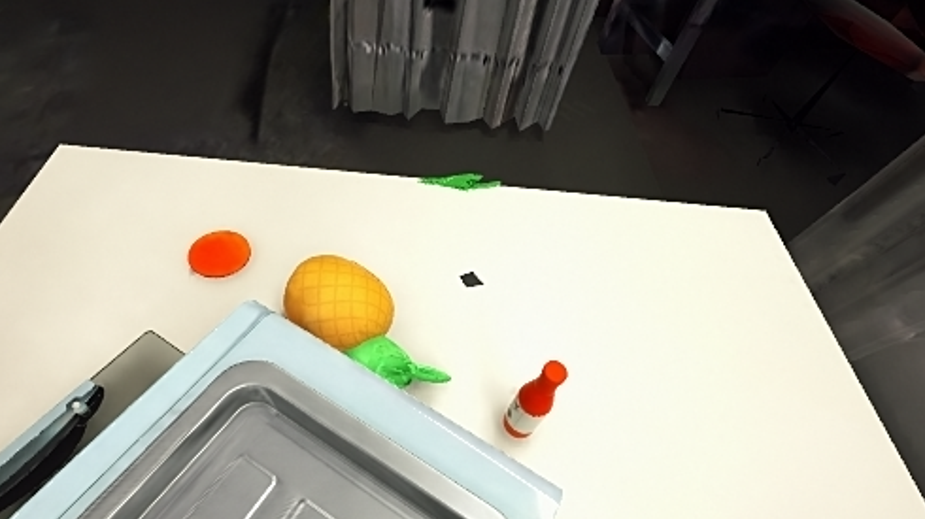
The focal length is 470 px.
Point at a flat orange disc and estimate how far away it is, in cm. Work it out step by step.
Position in the image: (216, 250)
Endpoints: (189, 253), (250, 253)
Size in pixels = 250 - 189 = 61 px
Physical size ≈ 6.1 cm
Depth = focal length * physical size / size in pixels = 470 * 6.1 / 61 = 47.0 cm
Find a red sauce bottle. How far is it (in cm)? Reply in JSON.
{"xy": [537, 399], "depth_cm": 35.3}
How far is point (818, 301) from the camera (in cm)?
87.9
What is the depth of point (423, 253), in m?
0.525
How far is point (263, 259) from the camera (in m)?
0.496
